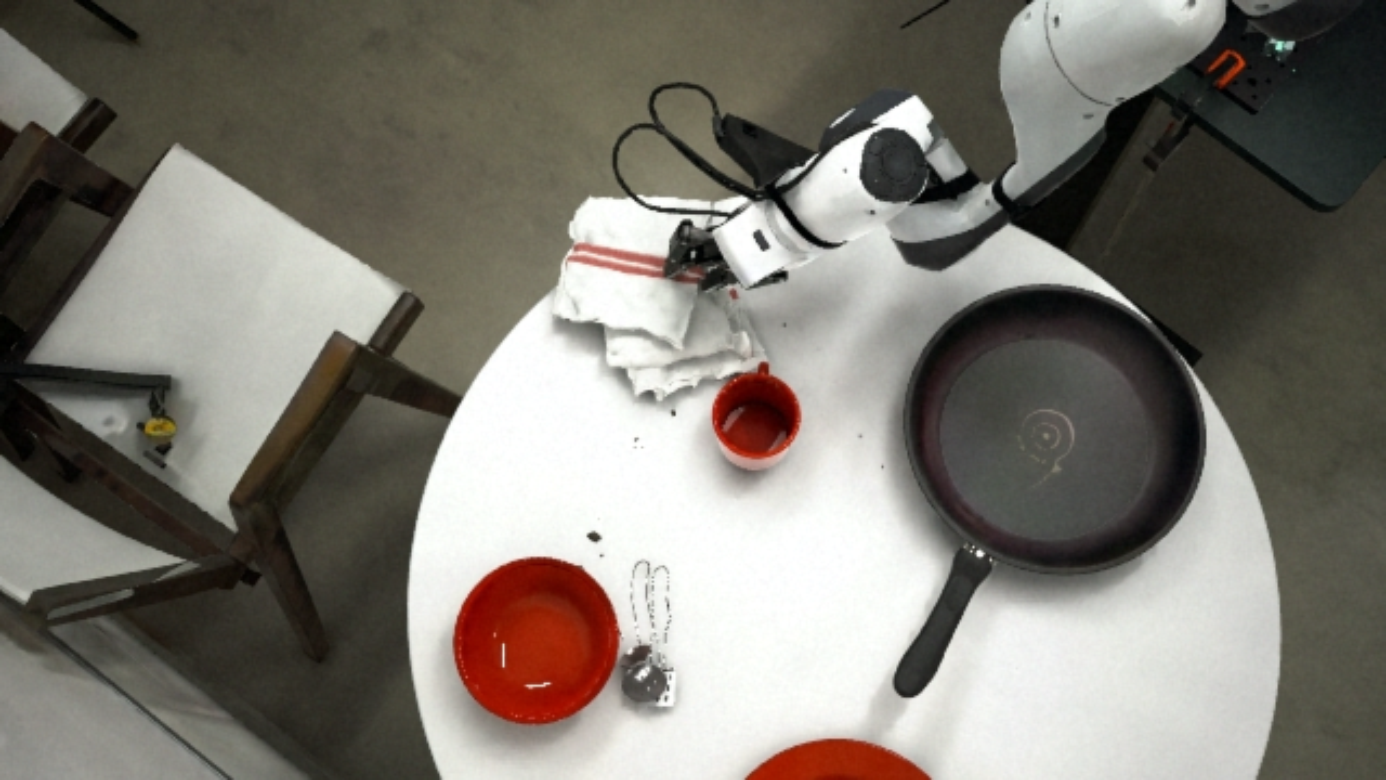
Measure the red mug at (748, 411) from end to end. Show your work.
Actual size ≈ 10.0 cm
Edge pixels: (725, 384), (785, 454)
Size in the image = √((785 − 725)² + (454 − 384)²) = 92 px
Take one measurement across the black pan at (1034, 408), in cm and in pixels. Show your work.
Actual size ≈ 27.8 cm
Edge pixels: (920, 488), (1193, 499)
Size in the image = √((1193 − 920)² + (499 − 488)²) = 273 px
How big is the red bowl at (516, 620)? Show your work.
Actual size ≈ 16.5 cm
Edge pixels: (476, 699), (595, 580)
Size in the image = √((595 − 476)² + (699 − 580)²) = 168 px
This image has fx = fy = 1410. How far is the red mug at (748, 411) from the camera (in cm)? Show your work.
Depth = focal length × actual size ÷ size in the image = 1410 × 10.0 ÷ 92 = 153.3 cm
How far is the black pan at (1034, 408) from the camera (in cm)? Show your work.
Depth = focal length × actual size ÷ size in the image = 1410 × 27.8 ÷ 273 = 143.6 cm
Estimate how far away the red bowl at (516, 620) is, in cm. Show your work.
Depth = focal length × actual size ÷ size in the image = 1410 × 16.5 ÷ 168 = 138.5 cm
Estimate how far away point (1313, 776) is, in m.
2.120
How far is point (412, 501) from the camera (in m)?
2.262
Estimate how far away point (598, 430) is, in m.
1.531
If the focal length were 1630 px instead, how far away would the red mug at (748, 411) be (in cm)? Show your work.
Depth = focal length × actual size ÷ size in the image = 1630 × 10.0 ÷ 92 = 177.2 cm
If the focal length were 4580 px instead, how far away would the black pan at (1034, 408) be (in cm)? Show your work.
Depth = focal length × actual size ÷ size in the image = 4580 × 27.8 ÷ 273 = 466.4 cm
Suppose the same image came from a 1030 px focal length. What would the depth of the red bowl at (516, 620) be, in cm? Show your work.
Depth = focal length × actual size ÷ size in the image = 1030 × 16.5 ÷ 168 = 101.2 cm
